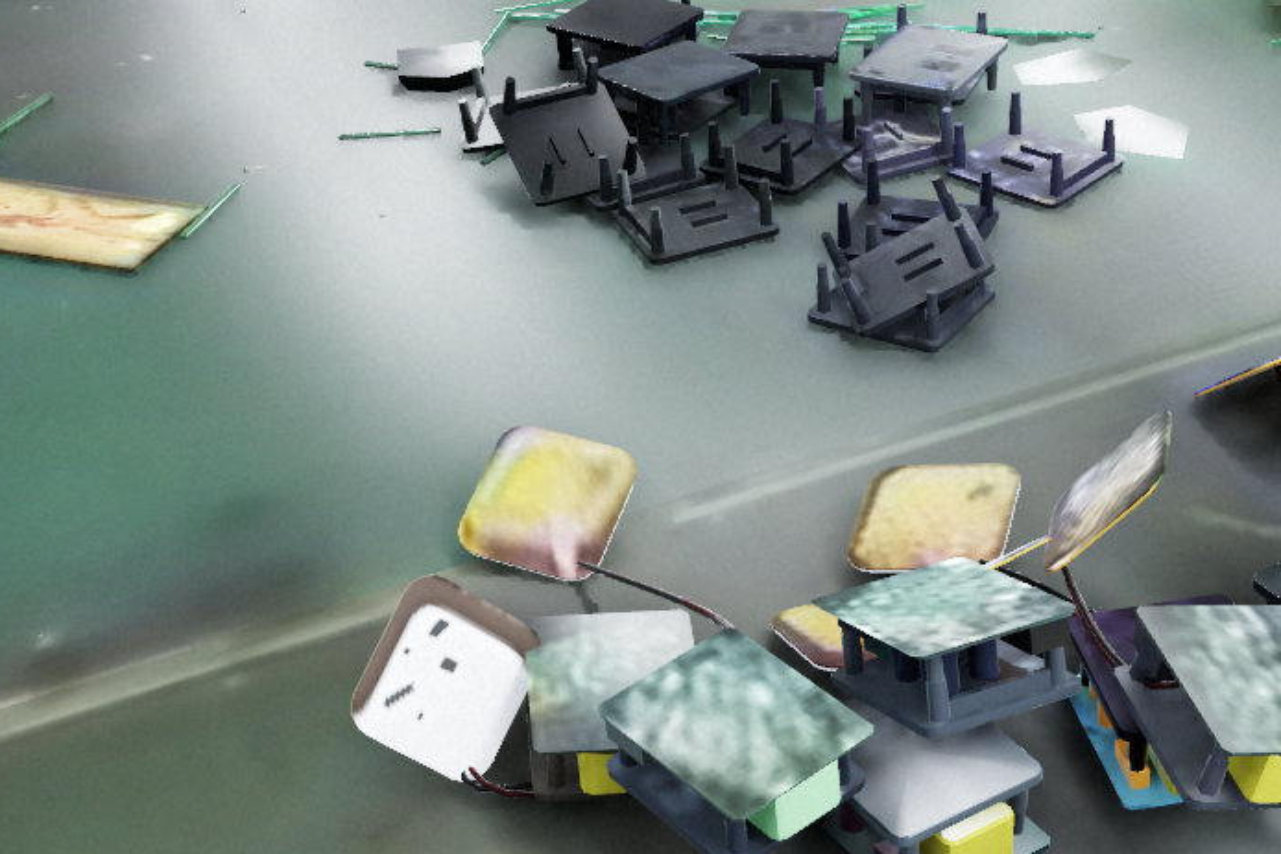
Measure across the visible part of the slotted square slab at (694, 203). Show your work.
Actual size ≈ 5.1 cm
Opposite edges: (616, 223), (769, 186)
Size in pixels = sqrt((769 - 616)^2 + (223 - 186)^2) = 157 px
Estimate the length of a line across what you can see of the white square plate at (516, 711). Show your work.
Actual size ≈ 4.4 cm
Opposite edges: (504, 796), (530, 616)
Size in pixels = sqrt((530 - 504)^2 + (796 - 616)^2) = 182 px
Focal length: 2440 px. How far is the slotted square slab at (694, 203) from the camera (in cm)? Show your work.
Depth = focal length * actual size / size in pixels = 2440 * 5.1 / 157 = 79.3 cm
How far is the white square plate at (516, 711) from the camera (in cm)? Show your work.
Depth = focal length * actual size / size in pixels = 2440 * 4.4 / 182 = 59.0 cm
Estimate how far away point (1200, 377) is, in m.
0.68
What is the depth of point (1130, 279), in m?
0.72
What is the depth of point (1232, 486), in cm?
63.1
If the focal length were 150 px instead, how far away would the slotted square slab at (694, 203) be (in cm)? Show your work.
Depth = focal length * actual size / size in pixels = 150 * 5.1 / 157 = 4.9 cm
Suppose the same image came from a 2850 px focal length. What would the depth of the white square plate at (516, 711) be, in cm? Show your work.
Depth = focal length * actual size / size in pixels = 2850 * 4.4 / 182 = 68.9 cm
